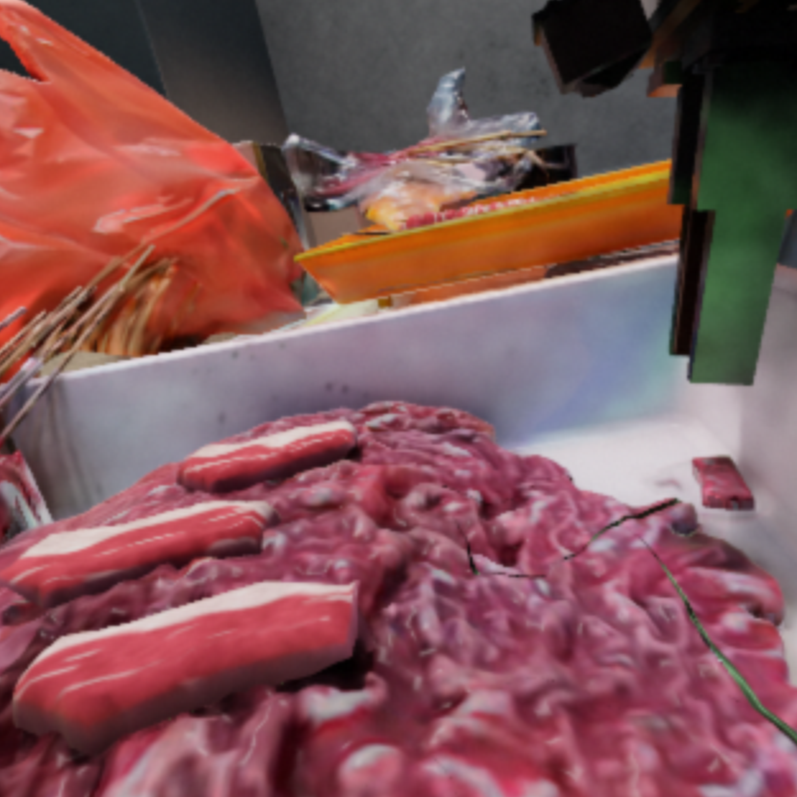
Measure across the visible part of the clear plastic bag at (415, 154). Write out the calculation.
Real size ≈ 25.2 cm
Edges: (301, 200), (520, 112)
Size in pixels = sqrt((520 - 301)^2 + (200 - 112)^2) = 236 px
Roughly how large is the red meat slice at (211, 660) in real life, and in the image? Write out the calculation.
Real size ≈ 5.9 cm
Edges: (13, 715), (357, 620)
Size in pixels = sqrt((357 - 13)^2 + (715 - 620)^2) = 357 px
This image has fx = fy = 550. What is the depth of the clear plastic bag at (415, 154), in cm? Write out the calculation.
Depth = focal length * real size / size in pixels = 550 * 25.2 / 236 = 58.7 cm
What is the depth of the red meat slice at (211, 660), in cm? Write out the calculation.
Depth = focal length * real size / size in pixels = 550 * 5.9 / 357 = 9.1 cm
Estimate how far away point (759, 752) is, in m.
0.088
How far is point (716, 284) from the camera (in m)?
0.143
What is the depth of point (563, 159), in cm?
59.8
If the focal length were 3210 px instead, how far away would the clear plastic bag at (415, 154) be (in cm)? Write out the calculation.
Depth = focal length * real size / size in pixels = 3210 * 25.2 / 236 = 342.8 cm
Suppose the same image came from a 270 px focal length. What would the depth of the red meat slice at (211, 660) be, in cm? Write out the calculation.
Depth = focal length * real size / size in pixels = 270 * 5.9 / 357 = 4.5 cm
